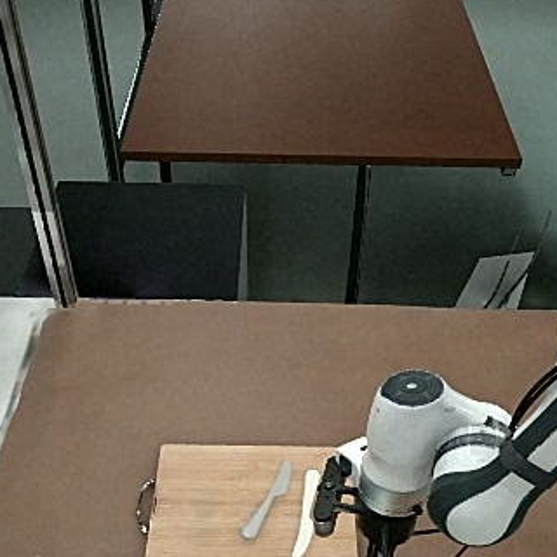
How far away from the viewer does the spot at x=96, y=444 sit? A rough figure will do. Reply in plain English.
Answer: Looking through the camera, the spot at x=96, y=444 is about 1.4 m away.
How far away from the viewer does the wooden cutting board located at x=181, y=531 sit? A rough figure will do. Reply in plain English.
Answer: Looking through the camera, the wooden cutting board located at x=181, y=531 is about 1.2 m away.
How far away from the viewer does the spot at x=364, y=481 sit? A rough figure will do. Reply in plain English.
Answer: Looking through the camera, the spot at x=364, y=481 is about 1.0 m away.
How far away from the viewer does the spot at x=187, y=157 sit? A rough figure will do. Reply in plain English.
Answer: Looking through the camera, the spot at x=187, y=157 is about 2.2 m away.
